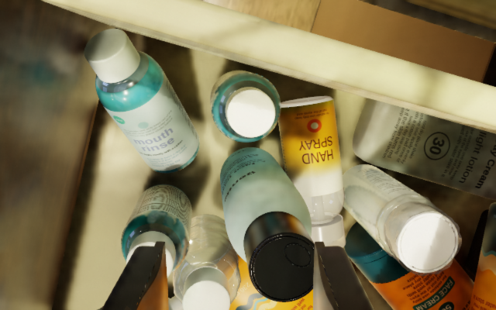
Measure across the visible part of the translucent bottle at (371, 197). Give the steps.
Physical size ≈ 3.4 cm
Opposite edges: (356, 220), (387, 174)
Apparent size = sqrt((387 - 356)^2 + (220 - 174)^2) = 55 px
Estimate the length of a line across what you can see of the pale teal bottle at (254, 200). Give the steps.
Physical size ≈ 3.6 cm
Opposite edges: (224, 212), (294, 185)
Apparent size = sqrt((294 - 224)^2 + (212 - 185)^2) = 75 px
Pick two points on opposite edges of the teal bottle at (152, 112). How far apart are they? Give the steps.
Physical size ≈ 3.5 cm
Opposite edges: (122, 131), (178, 98)
Apparent size = sqrt((178 - 122)^2 + (131 - 98)^2) = 65 px
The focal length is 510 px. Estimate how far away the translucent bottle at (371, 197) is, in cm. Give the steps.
Distance = focal length * physical size / apparent size = 510 * 3.4 / 55 = 31.5 cm
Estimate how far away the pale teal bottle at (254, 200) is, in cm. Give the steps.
Distance = focal length * physical size / apparent size = 510 * 3.6 / 75 = 24.5 cm
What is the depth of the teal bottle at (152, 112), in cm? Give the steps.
Distance = focal length * physical size / apparent size = 510 * 3.5 / 65 = 27.5 cm
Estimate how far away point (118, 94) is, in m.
0.248
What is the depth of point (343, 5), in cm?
85.2
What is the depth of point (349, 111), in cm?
32.9
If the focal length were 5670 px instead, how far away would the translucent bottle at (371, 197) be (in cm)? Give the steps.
Distance = focal length * physical size / apparent size = 5670 * 3.4 / 55 = 350.5 cm
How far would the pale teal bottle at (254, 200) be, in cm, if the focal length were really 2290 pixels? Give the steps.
Distance = focal length * physical size / apparent size = 2290 * 3.6 / 75 = 109.9 cm
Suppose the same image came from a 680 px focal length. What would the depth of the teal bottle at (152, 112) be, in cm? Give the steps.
Distance = focal length * physical size / apparent size = 680 * 3.5 / 65 = 36.6 cm
